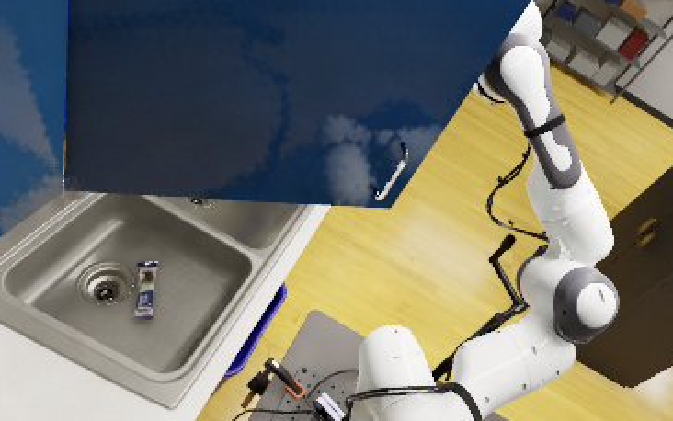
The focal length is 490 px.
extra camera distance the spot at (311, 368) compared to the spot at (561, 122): 1.7 feet.
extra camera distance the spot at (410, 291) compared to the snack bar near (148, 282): 4.0 feet.
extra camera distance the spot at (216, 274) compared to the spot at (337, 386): 0.8 feet.
